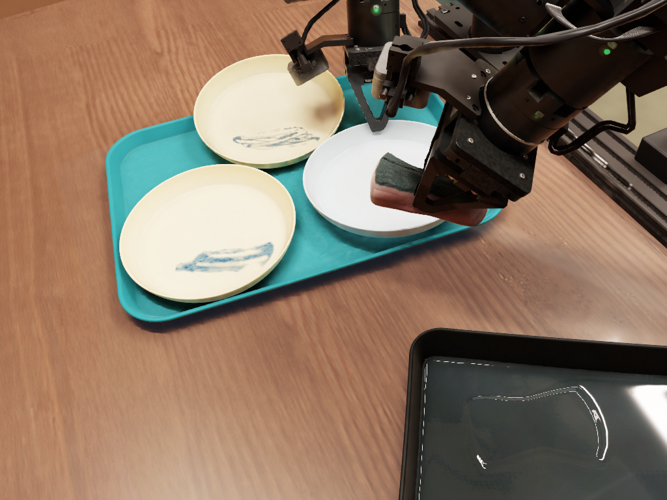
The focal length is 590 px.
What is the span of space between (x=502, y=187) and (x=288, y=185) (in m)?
0.317

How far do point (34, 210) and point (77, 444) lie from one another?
0.314m

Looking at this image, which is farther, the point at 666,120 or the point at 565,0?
the point at 666,120

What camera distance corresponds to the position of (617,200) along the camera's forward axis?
0.614 metres

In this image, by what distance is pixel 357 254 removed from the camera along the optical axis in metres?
0.599

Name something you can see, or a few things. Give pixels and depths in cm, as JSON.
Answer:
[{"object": "pale yellow plate", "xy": [212, 236], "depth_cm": 62.6}, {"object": "sponge", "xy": [389, 188], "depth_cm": 47.9}]

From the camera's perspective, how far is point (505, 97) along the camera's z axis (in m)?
0.386

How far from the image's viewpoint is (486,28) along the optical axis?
718mm

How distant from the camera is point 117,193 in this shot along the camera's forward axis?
2.225 ft

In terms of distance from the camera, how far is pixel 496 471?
0.445 metres

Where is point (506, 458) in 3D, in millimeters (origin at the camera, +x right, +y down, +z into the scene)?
(131, 159, 449)

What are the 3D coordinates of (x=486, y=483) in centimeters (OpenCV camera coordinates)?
(11.4, 17.4, 44.0)

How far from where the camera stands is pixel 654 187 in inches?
23.90

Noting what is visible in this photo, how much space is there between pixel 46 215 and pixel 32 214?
0.72 inches

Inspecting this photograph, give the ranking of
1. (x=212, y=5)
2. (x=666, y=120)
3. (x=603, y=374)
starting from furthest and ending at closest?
(x=666, y=120) → (x=212, y=5) → (x=603, y=374)

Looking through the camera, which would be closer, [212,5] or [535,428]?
[535,428]

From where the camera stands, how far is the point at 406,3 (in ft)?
2.998

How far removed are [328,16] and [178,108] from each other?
0.287 m
